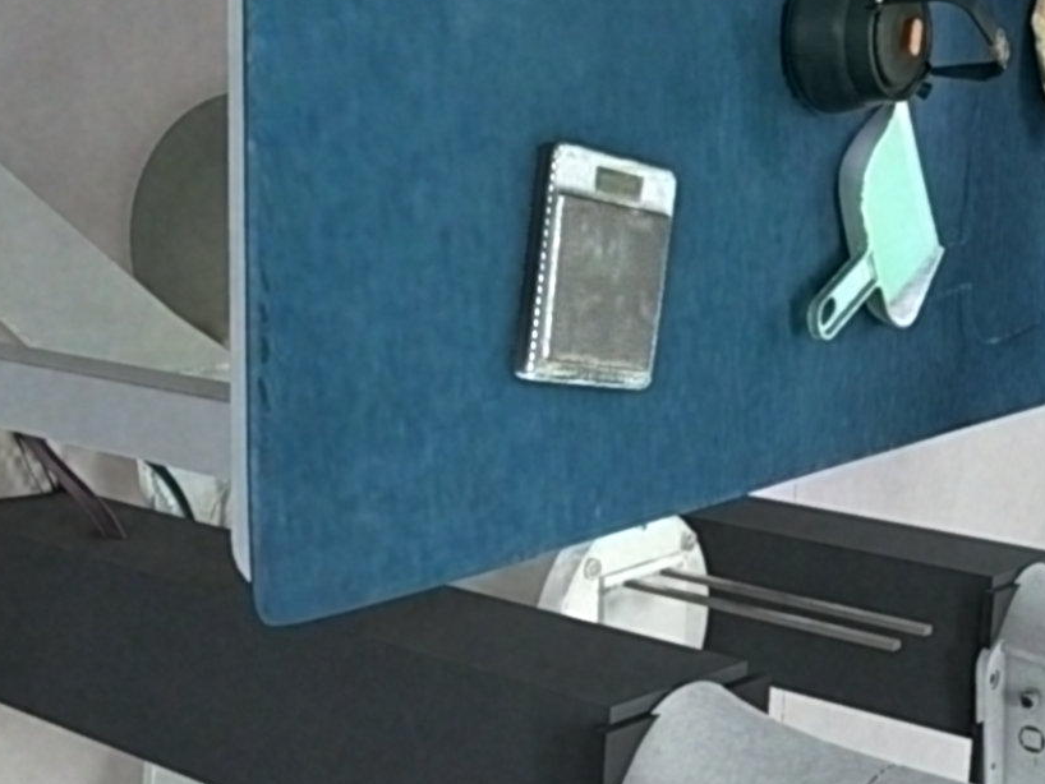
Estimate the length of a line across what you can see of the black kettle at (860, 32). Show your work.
Actual size: about 12.1 cm
Edges: (785, 45), (987, 11)
Apparent size = sqrt((987 - 785)^2 + (45 - 11)^2) = 205 px
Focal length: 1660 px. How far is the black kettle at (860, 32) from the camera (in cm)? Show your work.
Depth = focal length * actual size / apparent size = 1660 * 12.1 / 205 = 98.0 cm
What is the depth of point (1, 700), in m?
1.319
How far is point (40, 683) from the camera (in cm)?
128.7
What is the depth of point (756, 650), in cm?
150.2
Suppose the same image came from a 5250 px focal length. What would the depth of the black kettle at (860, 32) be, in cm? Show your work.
Depth = focal length * actual size / apparent size = 5250 * 12.1 / 205 = 309.9 cm
